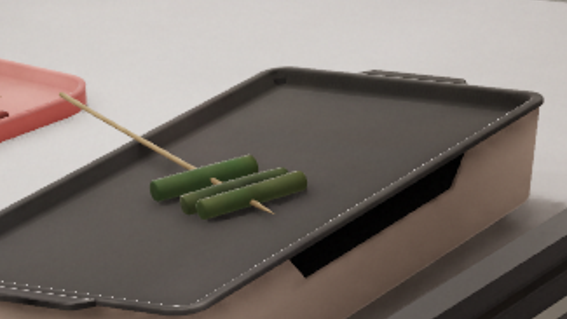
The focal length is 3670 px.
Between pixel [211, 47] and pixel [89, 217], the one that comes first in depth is pixel [89, 217].
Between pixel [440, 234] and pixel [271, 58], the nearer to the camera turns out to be pixel [440, 234].
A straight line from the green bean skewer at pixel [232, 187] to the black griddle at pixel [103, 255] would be 0.09 metres long.
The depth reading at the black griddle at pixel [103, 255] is 1.89 metres.
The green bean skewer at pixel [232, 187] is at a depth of 1.95 metres.
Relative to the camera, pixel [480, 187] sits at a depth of 2.01 metres.
